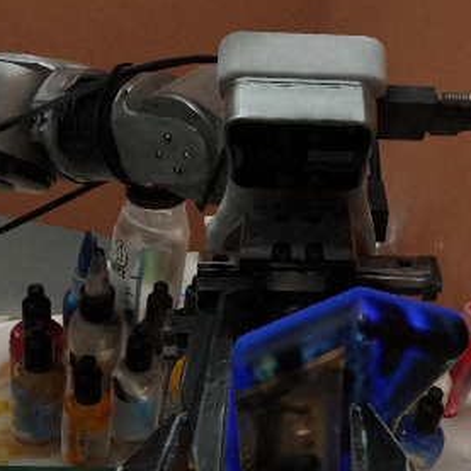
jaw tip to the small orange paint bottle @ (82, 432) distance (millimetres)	313
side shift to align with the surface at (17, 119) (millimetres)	left: 134
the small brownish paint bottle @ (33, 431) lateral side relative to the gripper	left
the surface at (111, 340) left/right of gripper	left
